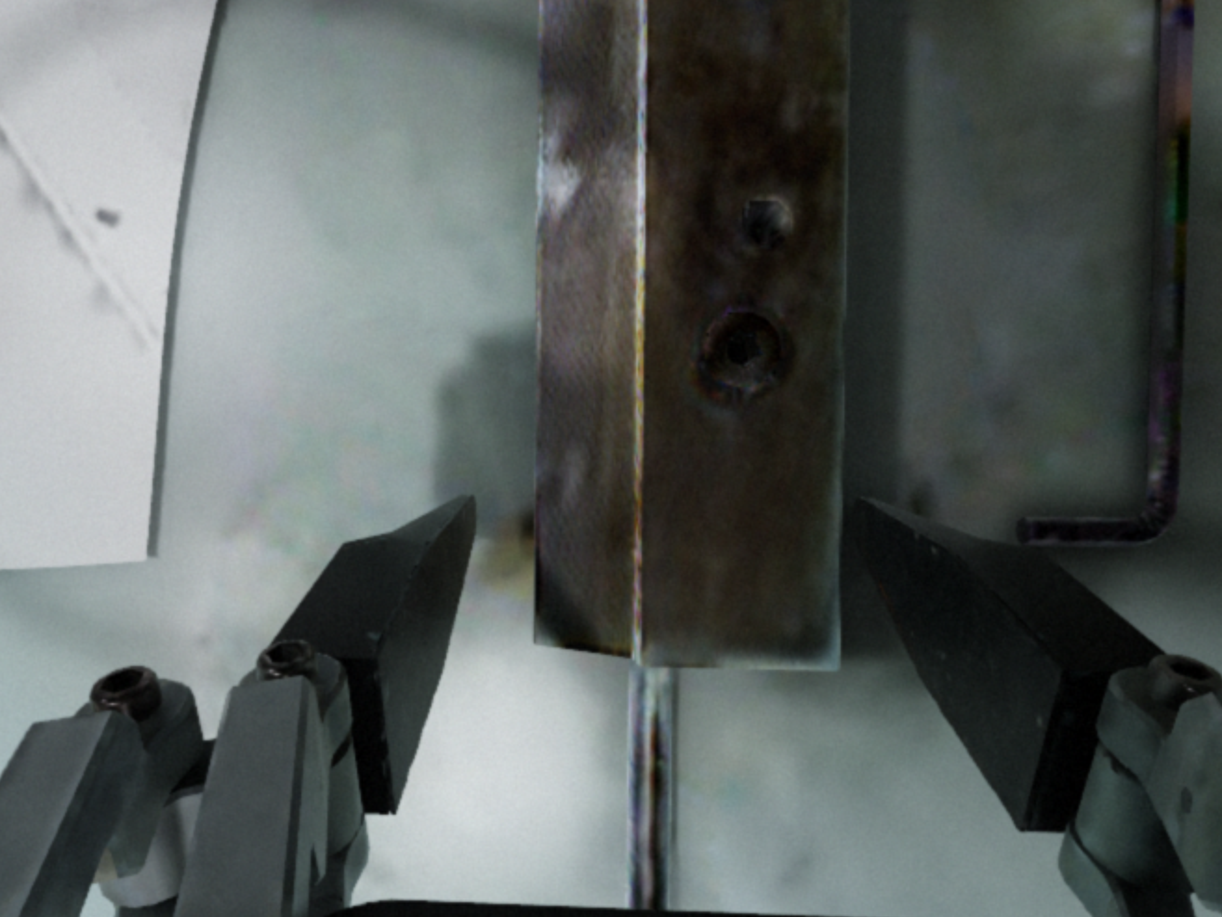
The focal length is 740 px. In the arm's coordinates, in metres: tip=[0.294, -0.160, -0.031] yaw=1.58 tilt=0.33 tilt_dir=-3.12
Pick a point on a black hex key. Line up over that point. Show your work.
Black hex key: pixel (1167, 432)
Going straight down, the gripper lands at: (656, 500)
Offset right in the picture ≈ 0.093 m
Offset up in the picture ≈ 0.014 m
Picture right, in the arm's axes = (cos(yaw), sin(yaw)) = (cos(1.58), sin(1.58)) = (-0.009, 1.000)
Picture up, in the arm's axes = (-sin(yaw), cos(yaw)) = (-1.000, -0.009)
Move = offset right * picture right + offset up * picture up = 0.093 * (-0.009, 1.000) + 0.014 * (-1.000, -0.009) = (-0.015, 0.093) m
New position = tip + move = (0.294, -0.160) + (-0.015, 0.093) = (0.279, -0.067) m
Length of the move = sqrt((-0.015)^2 + 0.093^2) = 0.094 m
Lined up before the move (within 0.02 m)? 0.094 >= 0.02, so no
